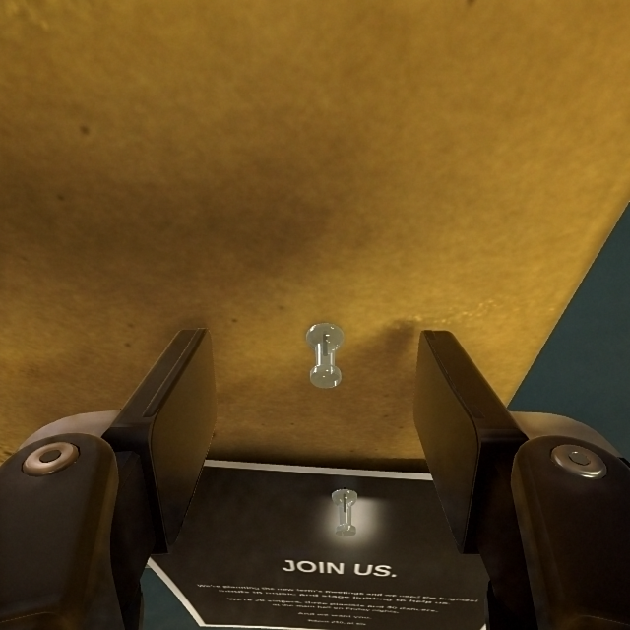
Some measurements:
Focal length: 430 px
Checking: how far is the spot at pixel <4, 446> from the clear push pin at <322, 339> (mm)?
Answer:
As the crow flies, the spot at pixel <4, 446> to the clear push pin at <322, 339> is 126 mm.
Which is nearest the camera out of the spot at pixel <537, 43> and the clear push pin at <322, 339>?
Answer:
Between the clear push pin at <322, 339> and the spot at pixel <537, 43>, the nearer to the camera turns out to be the spot at pixel <537, 43>.
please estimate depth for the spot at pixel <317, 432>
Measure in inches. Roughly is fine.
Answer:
The spot at pixel <317, 432> has a depth from the camera of 6 in.
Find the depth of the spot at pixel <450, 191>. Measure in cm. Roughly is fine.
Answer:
From the viewpoint of this photo, the spot at pixel <450, 191> is 8 cm away.
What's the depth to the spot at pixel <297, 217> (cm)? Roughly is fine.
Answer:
Along the camera's viewing axis, the spot at pixel <297, 217> is 8 cm out.
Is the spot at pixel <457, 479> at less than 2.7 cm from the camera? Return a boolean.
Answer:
False
